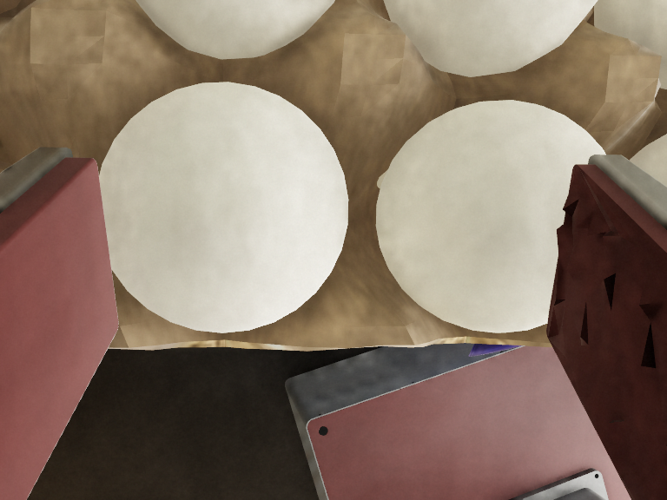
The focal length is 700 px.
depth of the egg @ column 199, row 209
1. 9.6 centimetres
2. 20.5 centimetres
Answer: 1
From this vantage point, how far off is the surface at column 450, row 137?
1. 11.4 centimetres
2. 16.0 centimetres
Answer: 1
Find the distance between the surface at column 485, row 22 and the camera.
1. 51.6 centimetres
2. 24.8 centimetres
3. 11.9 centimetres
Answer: 3
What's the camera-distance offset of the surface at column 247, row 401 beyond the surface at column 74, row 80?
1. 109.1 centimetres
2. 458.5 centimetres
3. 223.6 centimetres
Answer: 1
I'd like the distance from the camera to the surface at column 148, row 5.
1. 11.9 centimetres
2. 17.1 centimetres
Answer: 1
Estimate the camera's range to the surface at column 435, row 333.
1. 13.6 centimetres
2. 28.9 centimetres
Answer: 1
